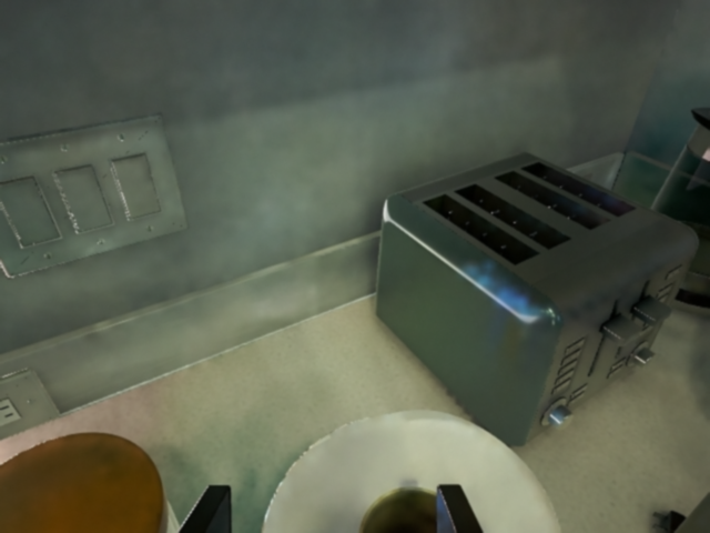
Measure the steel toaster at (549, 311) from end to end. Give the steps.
Physical size ≈ 34.4 cm
Edge pixels: (380, 234), (654, 360)
Size in the image = √((654 − 380)² + (360 − 234)²) = 302 px
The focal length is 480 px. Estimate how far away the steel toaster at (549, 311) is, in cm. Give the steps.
Depth = focal length × physical size ÷ size in the image = 480 × 34.4 ÷ 302 = 54.7 cm
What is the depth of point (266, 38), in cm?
45.4
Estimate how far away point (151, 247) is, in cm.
50.7
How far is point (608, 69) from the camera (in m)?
0.739
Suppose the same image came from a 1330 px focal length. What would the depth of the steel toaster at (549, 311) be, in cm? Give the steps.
Depth = focal length × physical size ÷ size in the image = 1330 × 34.4 ÷ 302 = 151.5 cm
